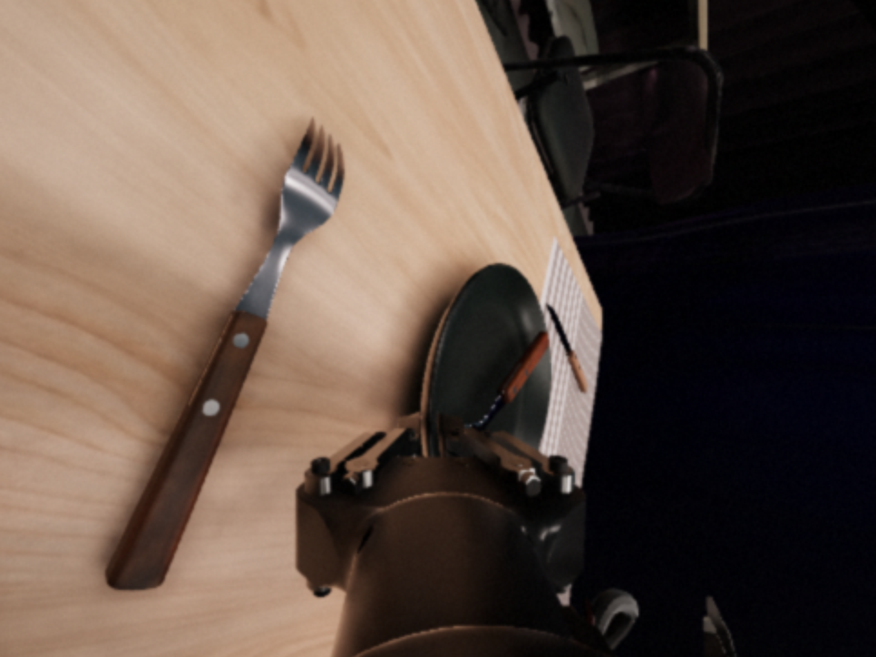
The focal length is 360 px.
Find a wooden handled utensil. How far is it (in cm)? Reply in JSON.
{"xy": [164, 492], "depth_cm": 12.4}
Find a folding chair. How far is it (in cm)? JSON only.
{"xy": [559, 86], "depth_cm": 95.8}
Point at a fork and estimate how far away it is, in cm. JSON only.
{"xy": [508, 391], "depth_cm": 28.4}
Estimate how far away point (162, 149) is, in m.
0.133
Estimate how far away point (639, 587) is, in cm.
105.6
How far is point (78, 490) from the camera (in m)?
0.117
